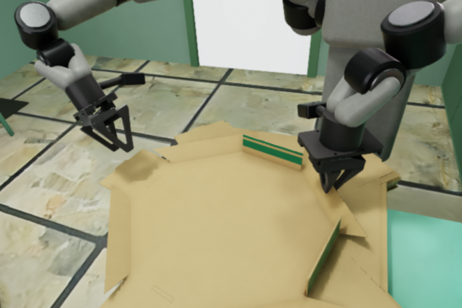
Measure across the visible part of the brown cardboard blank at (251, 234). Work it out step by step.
Actual size ≈ 37.0 cm
Endpoints: (106, 257), (355, 218)
Size in the image = sqrt((355 - 106)^2 + (257 - 218)^2) = 252 px
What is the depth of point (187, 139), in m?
0.740
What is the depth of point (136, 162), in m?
0.687
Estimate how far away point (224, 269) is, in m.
0.485
